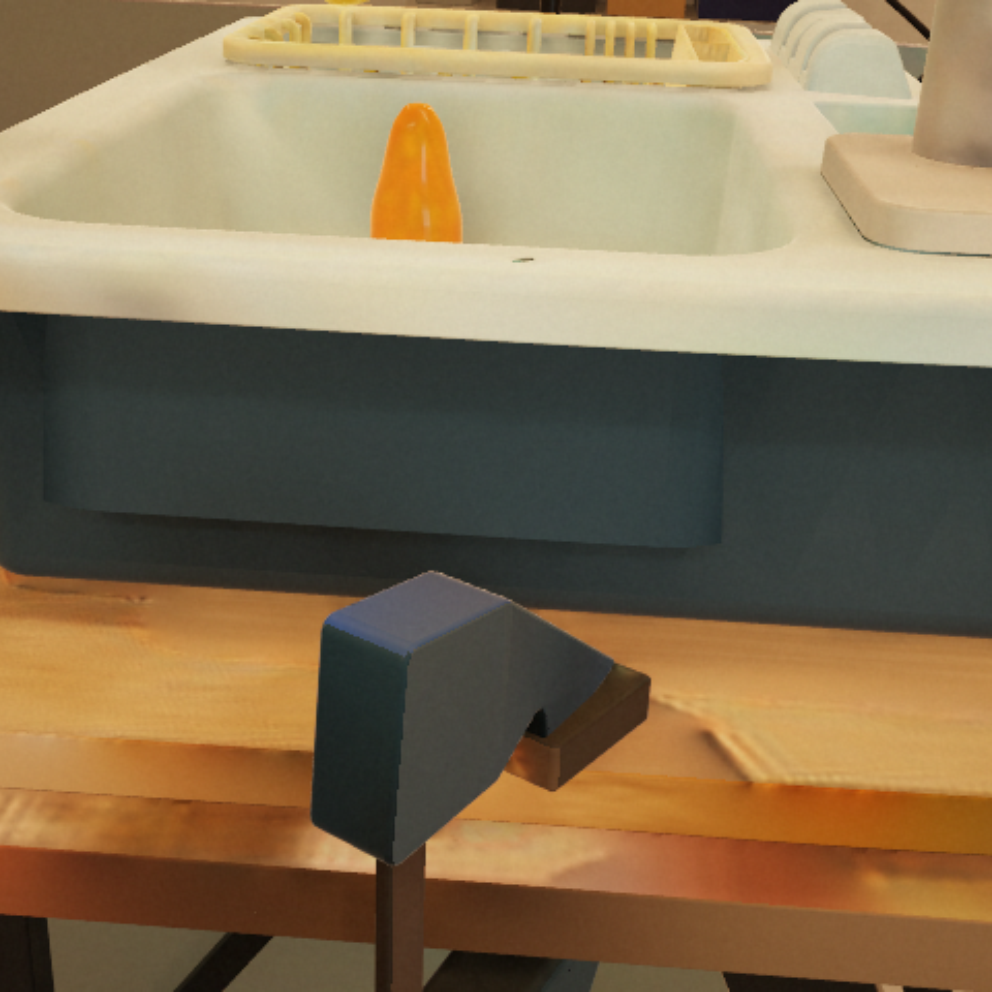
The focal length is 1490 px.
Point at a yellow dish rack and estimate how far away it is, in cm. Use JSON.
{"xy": [728, 52], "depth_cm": 53.6}
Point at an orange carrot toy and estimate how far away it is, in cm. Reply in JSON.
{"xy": [424, 166], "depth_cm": 43.8}
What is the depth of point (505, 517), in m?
0.303
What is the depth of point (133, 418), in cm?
30.0
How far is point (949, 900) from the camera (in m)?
0.258
